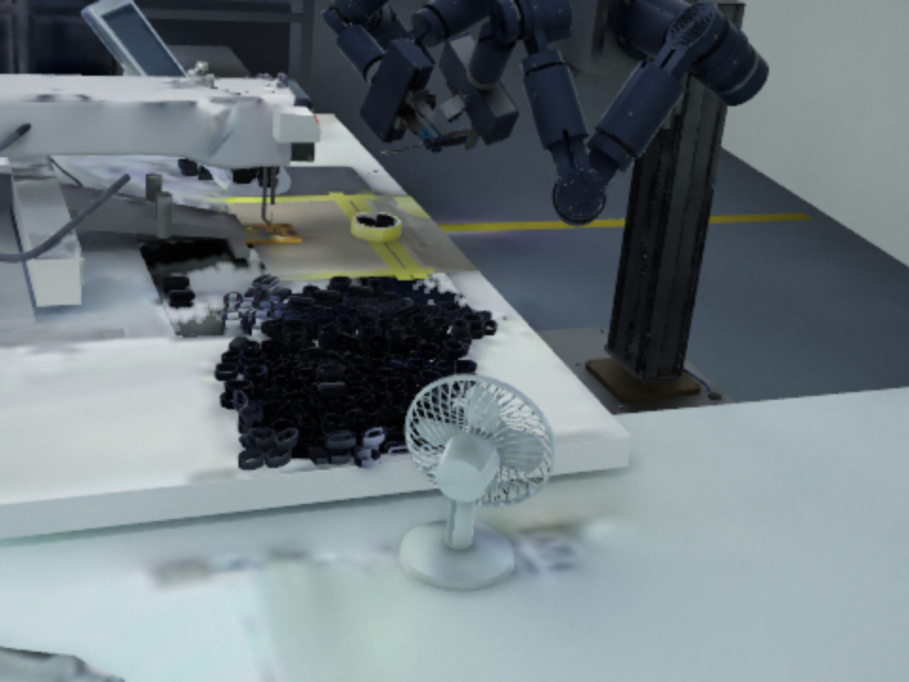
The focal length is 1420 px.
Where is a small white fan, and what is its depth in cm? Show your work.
Location: (480, 565)
Opposite edges: (474, 590), (483, 375)
Size in pixels = sqrt((483 - 474)^2 + (590 - 375)^2) = 215 px
Real size: about 25.1 cm
Distance = focal length * real size / size in pixels = 1420 * 25.1 / 215 = 165.8 cm
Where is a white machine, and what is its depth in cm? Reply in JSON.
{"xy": [222, 112], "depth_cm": 221.0}
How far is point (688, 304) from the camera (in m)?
2.857
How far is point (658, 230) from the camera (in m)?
2.724
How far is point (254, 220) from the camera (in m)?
2.491
